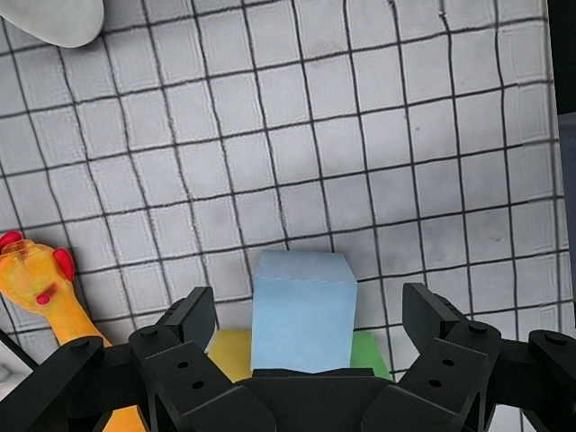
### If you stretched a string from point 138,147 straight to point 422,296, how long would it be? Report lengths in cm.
24.6 centimetres.

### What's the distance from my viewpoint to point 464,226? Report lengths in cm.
27.8 centimetres.

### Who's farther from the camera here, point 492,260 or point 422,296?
Point 492,260.

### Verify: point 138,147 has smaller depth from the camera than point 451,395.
No.

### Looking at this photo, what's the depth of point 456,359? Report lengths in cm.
7.4 centimetres.

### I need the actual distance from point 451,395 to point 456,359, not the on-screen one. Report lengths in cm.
1.3 centimetres.

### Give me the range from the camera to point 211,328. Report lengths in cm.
13.9 centimetres.

